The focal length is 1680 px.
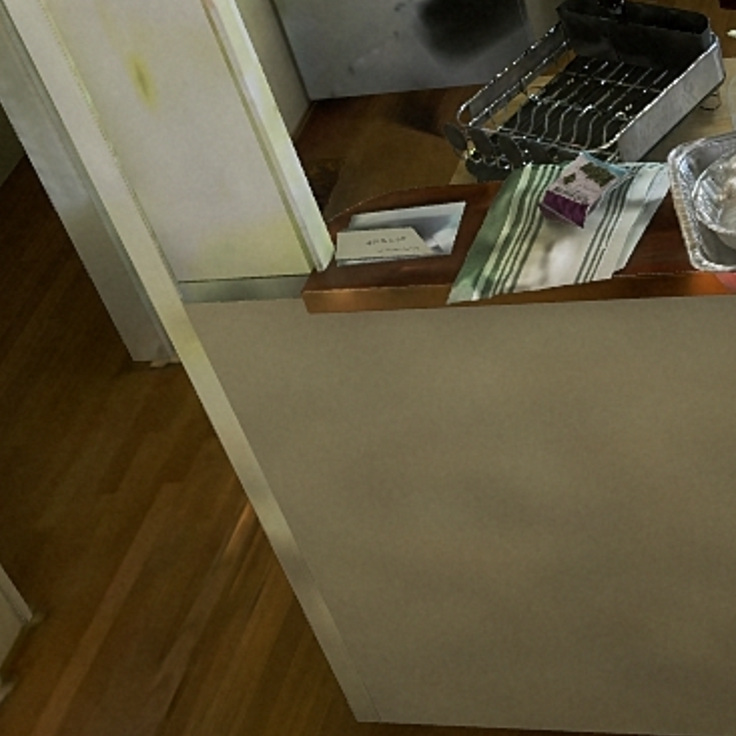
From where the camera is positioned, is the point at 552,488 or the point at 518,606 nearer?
the point at 552,488

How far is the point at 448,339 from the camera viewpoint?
2.45m

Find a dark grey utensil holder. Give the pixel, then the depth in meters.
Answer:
(654, 33), 2.710 meters

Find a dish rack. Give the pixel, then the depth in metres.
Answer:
(702, 77), 2.659 metres

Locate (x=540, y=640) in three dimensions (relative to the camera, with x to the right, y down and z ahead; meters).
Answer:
(0.297, 0.469, 2.874)

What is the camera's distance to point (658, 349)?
234.8 centimetres

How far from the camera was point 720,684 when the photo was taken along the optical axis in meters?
2.82

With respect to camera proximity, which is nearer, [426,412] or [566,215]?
[566,215]

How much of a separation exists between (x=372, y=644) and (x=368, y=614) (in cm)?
8.6

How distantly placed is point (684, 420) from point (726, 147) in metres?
0.41

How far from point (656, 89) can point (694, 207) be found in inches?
23.43

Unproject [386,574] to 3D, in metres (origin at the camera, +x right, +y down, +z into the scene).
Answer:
(0.032, 0.353, 2.870)

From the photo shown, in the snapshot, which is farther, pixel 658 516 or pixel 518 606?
pixel 518 606

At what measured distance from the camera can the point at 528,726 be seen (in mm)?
3058

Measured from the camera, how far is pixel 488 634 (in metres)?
2.90

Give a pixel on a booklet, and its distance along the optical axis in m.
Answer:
[438, 223], 2.444 m

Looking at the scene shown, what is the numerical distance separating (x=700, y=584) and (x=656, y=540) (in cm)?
11.6

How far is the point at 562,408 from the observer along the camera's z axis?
97.61 inches

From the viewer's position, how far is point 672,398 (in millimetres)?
2402

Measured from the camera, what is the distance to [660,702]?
114.10 inches
